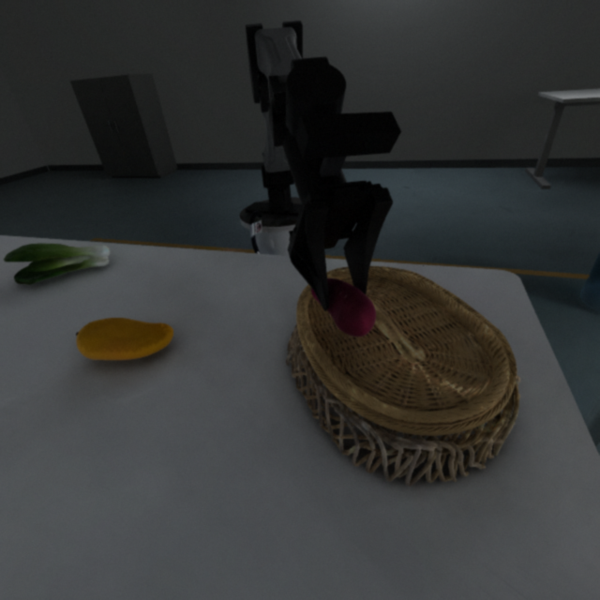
how much deeper in the frame is the green bok choy at (x=82, y=257) than pixel (x=372, y=519)
Answer in mm. Number only. -> 434
what depth is the purple sweet potato at (x=345, y=312) at
Answer in mm. Number only. -> 346
Depth to the brown wicker basket at (x=397, y=383), please. Answer in mm. Number only. -> 331
